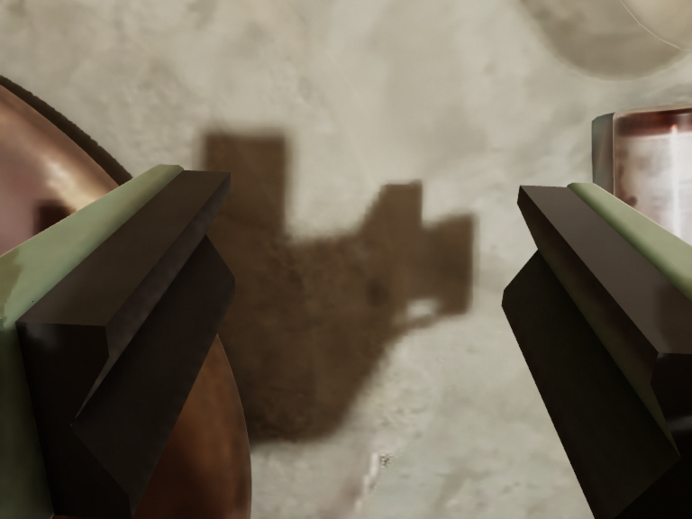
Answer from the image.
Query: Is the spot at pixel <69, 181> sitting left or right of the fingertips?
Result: Left
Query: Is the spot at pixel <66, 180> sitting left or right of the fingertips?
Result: Left
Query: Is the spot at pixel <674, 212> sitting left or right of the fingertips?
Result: Right
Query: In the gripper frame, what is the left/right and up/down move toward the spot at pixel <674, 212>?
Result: Right: 8.7 centimetres, down: 1.9 centimetres
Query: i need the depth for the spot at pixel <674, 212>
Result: Approximately 17.1 centimetres
